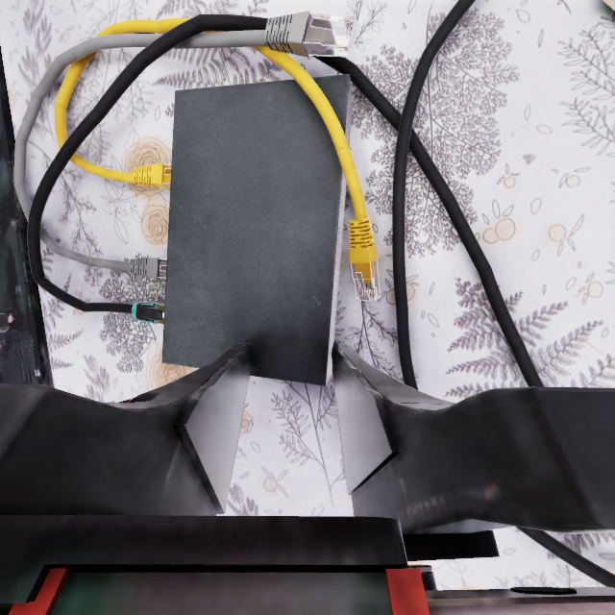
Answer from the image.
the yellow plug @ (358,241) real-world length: 0.04 m
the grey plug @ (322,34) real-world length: 0.04 m
